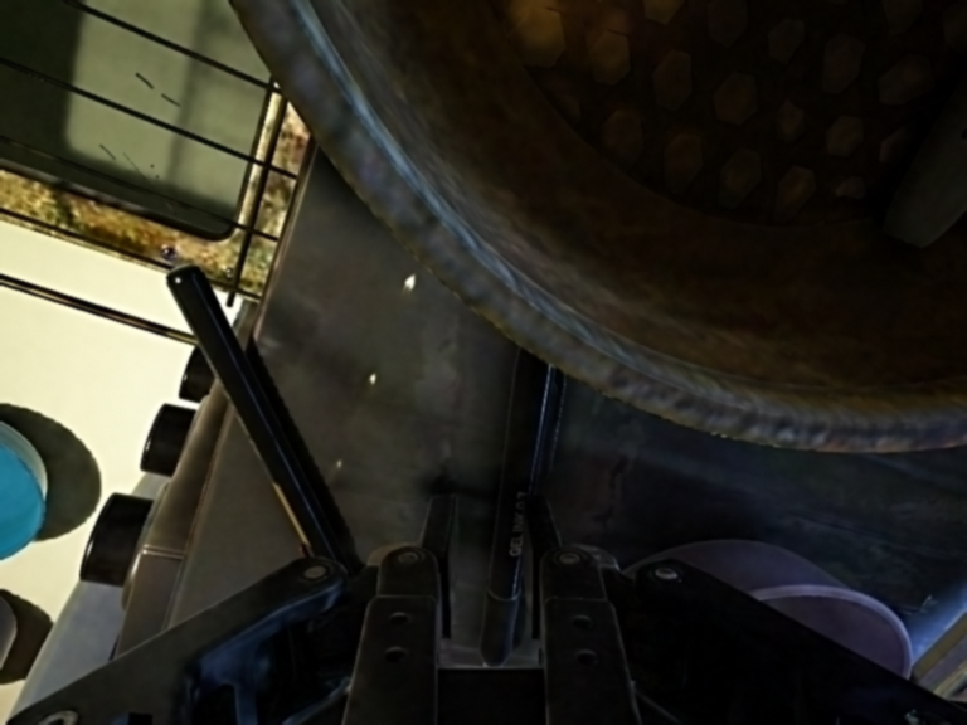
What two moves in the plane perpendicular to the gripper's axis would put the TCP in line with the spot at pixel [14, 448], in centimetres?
29.6 left and 4.1 down
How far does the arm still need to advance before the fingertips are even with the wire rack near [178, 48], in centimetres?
6.4
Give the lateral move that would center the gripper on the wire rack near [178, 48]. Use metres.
0.107 left
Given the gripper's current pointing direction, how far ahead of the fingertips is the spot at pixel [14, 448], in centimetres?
20.9
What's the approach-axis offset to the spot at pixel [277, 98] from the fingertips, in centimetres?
14.0
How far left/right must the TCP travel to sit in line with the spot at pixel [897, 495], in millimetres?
143 right
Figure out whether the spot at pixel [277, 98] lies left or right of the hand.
left
